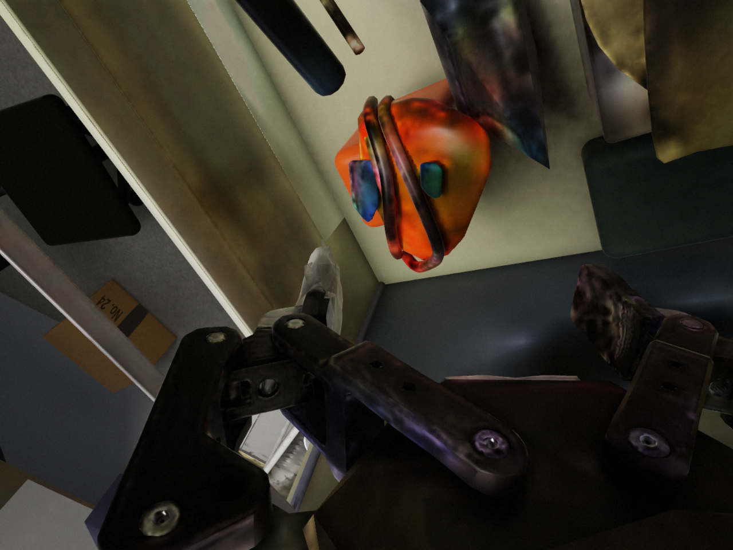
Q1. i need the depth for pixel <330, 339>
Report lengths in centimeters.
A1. 10.6 cm.

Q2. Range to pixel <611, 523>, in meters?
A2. About 0.067 m from the camera.

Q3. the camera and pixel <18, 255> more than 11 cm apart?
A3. yep

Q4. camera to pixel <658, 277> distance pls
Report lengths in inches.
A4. Pixel <658, 277> sits about 12.7 in away.

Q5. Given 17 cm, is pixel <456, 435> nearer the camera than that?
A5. yep

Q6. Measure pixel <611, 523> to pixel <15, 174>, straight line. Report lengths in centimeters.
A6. Around 172.4 cm, point to point.

